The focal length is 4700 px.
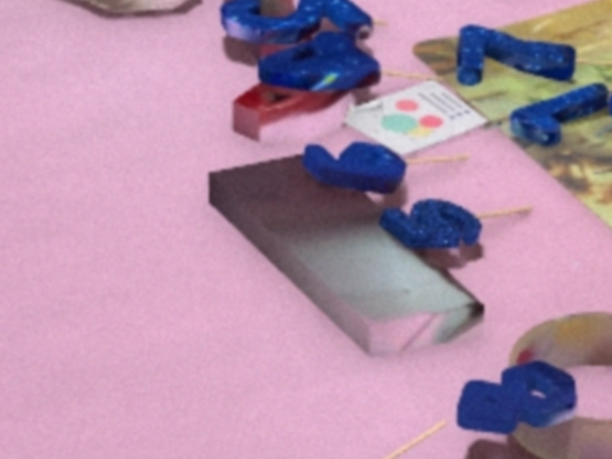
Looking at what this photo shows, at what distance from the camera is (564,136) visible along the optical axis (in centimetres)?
237.8

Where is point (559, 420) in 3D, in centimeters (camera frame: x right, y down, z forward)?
(11.5, 8.7, 213.0)

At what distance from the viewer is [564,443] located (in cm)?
214.3

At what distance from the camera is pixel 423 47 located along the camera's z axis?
2.447 m

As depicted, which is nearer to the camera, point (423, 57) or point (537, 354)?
point (537, 354)

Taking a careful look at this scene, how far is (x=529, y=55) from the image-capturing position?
2424 mm

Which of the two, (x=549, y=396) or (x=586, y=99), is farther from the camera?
(x=586, y=99)

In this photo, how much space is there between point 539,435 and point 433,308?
0.104 m

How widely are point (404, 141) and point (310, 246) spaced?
12.8 cm

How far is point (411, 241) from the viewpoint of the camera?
7.413 ft

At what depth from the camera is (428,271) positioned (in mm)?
2250

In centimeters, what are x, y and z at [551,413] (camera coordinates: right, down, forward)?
(11.1, 8.3, 212.5)

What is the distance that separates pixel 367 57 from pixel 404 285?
7.31 inches

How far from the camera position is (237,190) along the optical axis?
2.307 metres

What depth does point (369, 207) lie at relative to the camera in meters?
2.295

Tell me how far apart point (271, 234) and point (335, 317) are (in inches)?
2.42
